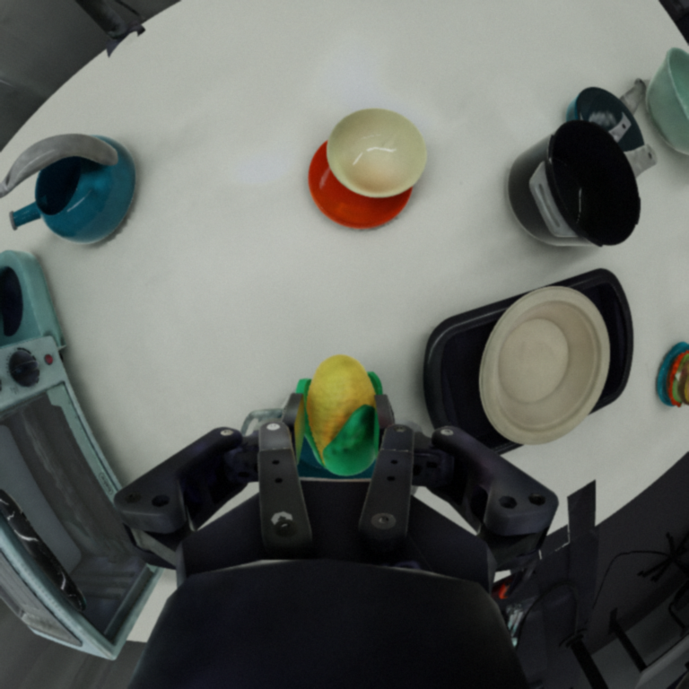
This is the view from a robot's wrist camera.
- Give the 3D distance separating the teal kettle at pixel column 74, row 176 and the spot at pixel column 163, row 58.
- 17.3 centimeters
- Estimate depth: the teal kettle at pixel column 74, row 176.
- 27.5 centimeters
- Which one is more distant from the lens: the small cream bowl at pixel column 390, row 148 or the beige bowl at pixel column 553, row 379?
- The beige bowl
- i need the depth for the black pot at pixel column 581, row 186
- 27.6 centimeters
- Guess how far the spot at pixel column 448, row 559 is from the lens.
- 6.8 centimeters
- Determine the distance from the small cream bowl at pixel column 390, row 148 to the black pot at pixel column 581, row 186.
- 21.4 centimeters
